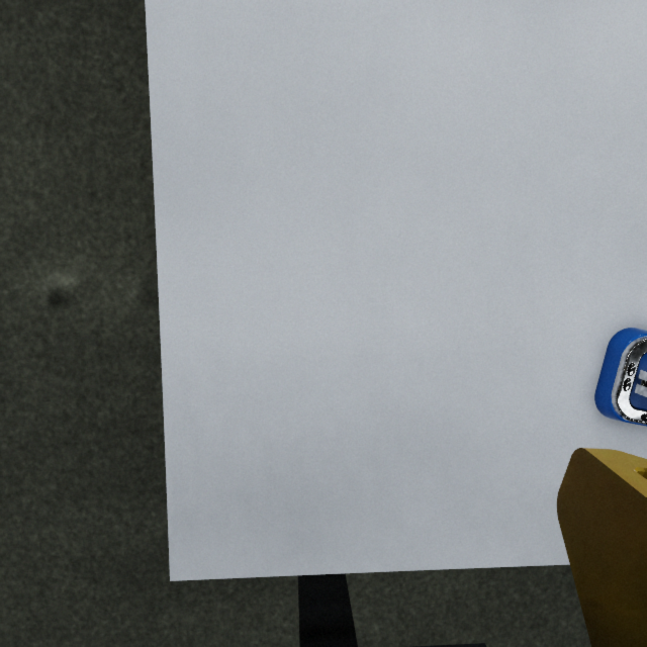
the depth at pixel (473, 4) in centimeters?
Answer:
35.9 centimeters
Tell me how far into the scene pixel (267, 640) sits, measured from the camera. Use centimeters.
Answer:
108.8 centimeters
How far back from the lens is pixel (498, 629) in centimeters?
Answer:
111.0 centimeters
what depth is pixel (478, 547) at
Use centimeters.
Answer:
39.8 centimeters
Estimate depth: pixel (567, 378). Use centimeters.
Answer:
38.9 centimeters
